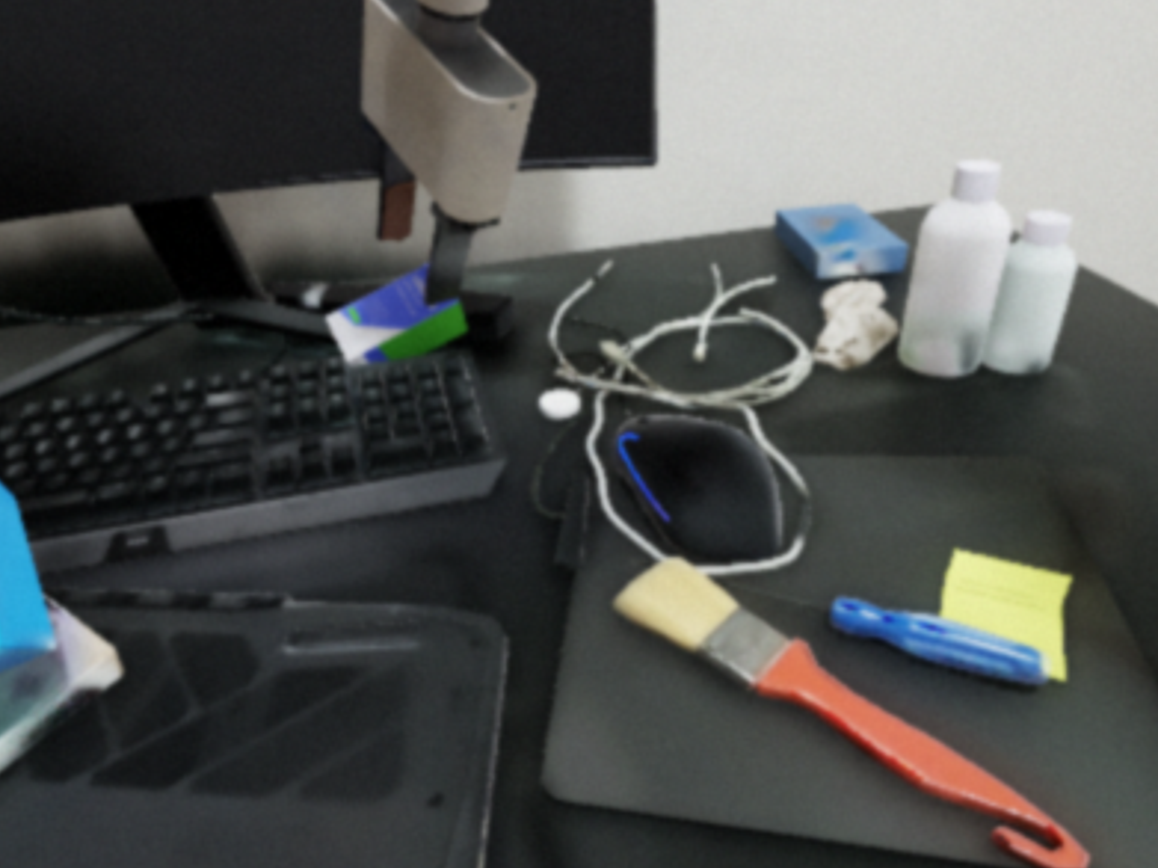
Q1. In the actual world, the black mouse located at (x=715, y=519) is how far from the blue screwdriver located at (x=919, y=632)?
A1. Around 4.1 inches

Q2. 2 inches of clearance, enough for the black mouse located at (x=715, y=519)?
A2. No

Q3. What is the length of the white bottle located at (x=946, y=256) at its widest or tallest, whichever is longer?
A3. Around 5.6 inches

Q4. Depth reading at the black keyboard located at (x=383, y=416)?
A4. Around 21.4 inches

